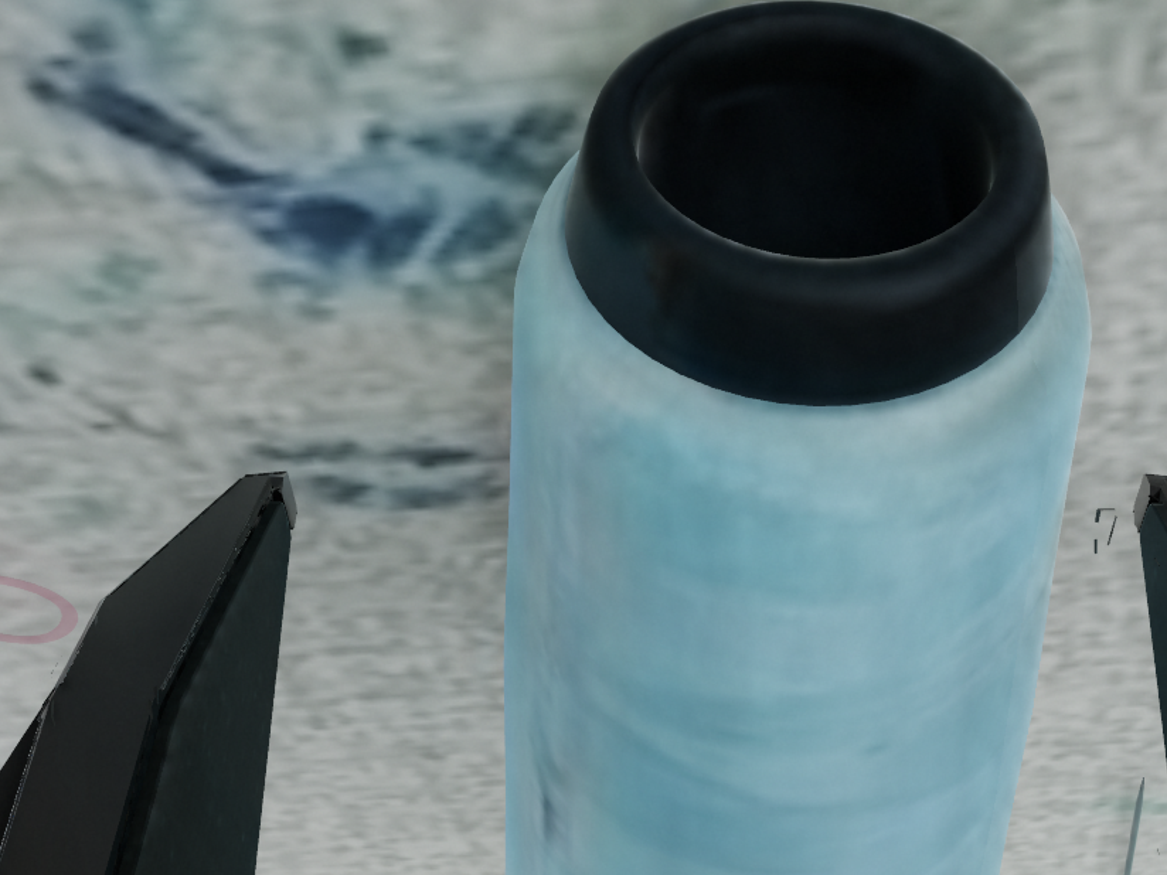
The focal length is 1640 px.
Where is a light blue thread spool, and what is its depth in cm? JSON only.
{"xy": [826, 436], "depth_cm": 9.5}
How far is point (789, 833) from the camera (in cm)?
11.9
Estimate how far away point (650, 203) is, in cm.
9.5
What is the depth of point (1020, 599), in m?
0.113
